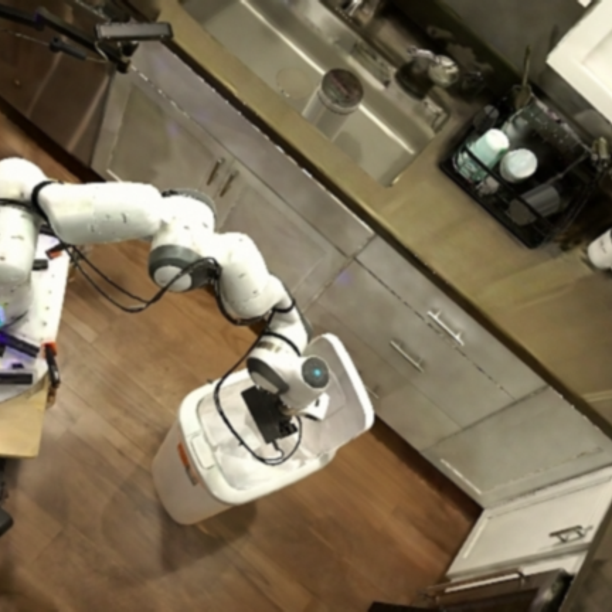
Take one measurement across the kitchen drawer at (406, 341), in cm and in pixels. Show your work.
Actual size ≈ 60.1 cm
Edges: (334, 277), (490, 416)
Size in pixels = √((490 − 334)² + (416 − 277)²) = 209 px
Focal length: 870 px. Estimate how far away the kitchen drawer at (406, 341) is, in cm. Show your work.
Distance = focal length × actual size / size in pixels = 870 × 60.1 / 209 = 250.2 cm
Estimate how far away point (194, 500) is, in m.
2.337
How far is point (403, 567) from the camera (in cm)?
285.7
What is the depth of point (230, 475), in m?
2.213
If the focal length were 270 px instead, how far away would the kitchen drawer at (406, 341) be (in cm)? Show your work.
Distance = focal length × actual size / size in pixels = 270 × 60.1 / 209 = 77.6 cm
